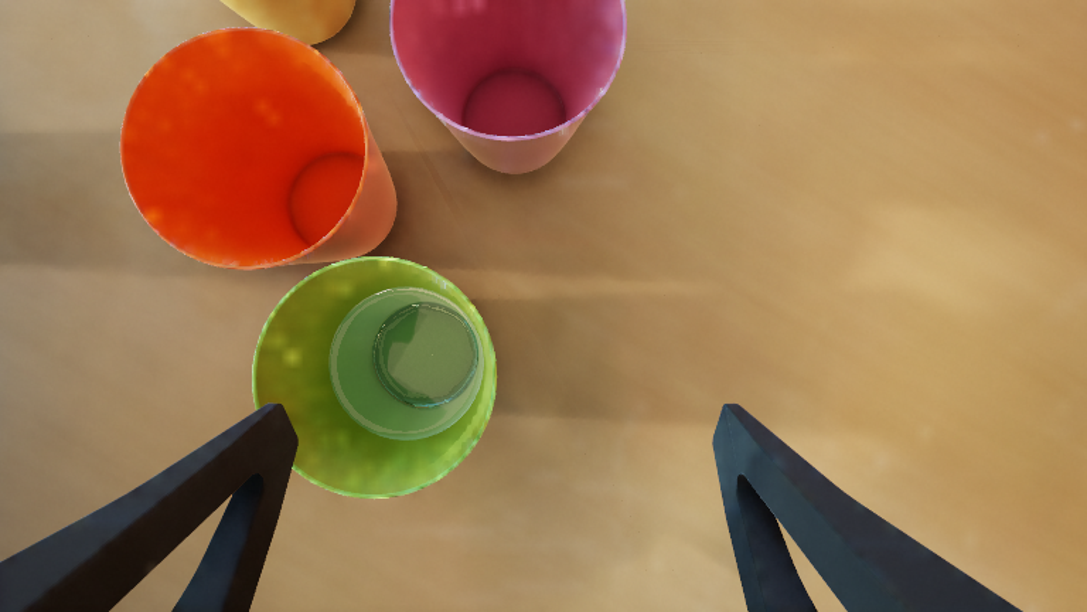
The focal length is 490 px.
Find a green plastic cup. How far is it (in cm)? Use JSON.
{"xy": [423, 370], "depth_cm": 19.7}
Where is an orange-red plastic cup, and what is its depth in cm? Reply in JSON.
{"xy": [285, 183], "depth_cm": 22.9}
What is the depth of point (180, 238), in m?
0.157
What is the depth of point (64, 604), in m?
0.062
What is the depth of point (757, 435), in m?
0.095
